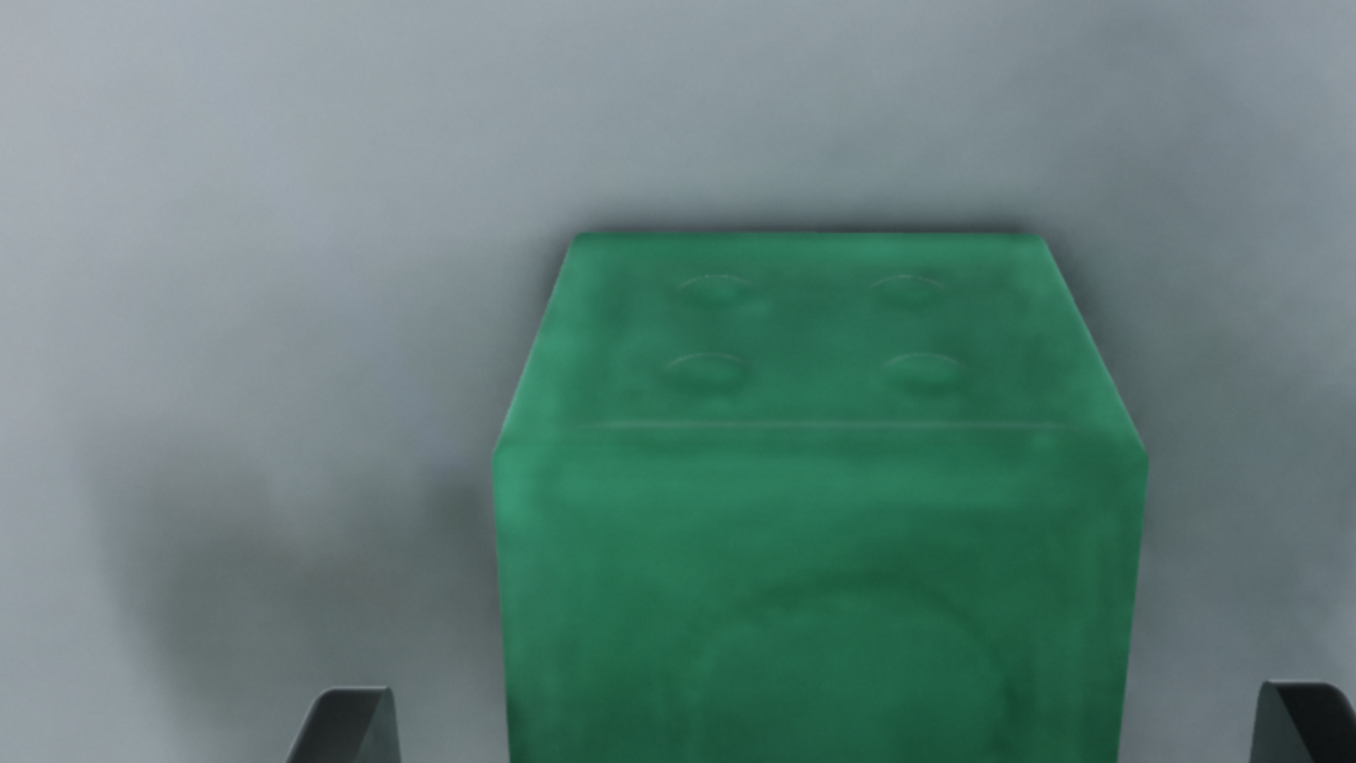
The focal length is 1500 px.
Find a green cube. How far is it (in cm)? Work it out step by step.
Location: (869, 447)
Endpoints: (497, 572), (1138, 572)
Size in pixels = 1138 − 497 = 641 px
Physical size ≈ 5.3 cm
Distance from the camera = focal length × physical size ÷ size in pixels = 1500 × 5.3 ÷ 641 = 12.4 cm
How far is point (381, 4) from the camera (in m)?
0.163
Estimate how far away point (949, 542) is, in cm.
12.5
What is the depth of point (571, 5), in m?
0.163
